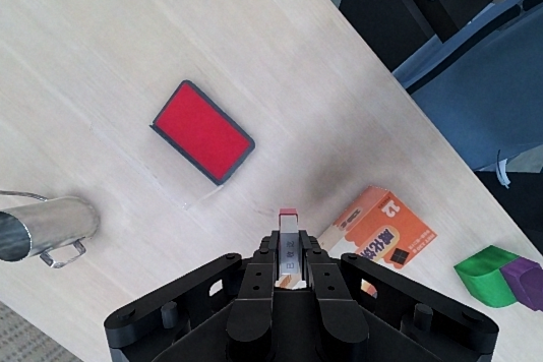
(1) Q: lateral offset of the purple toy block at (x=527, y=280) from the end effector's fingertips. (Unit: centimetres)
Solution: Right 29.0 cm
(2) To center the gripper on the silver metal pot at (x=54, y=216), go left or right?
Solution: Left
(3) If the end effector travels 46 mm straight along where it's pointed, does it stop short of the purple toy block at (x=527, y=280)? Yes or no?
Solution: Yes
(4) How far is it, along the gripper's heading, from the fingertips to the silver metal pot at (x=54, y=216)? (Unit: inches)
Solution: Approx. 3.6 in
